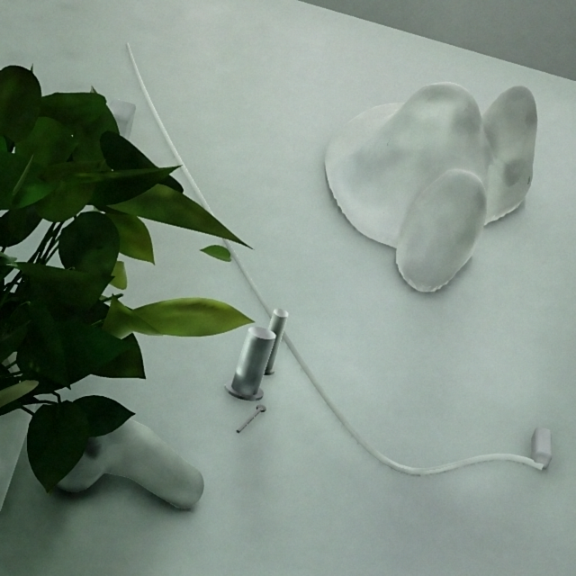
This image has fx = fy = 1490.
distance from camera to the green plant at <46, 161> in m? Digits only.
1.03
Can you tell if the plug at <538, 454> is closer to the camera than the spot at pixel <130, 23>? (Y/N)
Y
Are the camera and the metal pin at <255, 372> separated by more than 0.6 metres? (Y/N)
Y
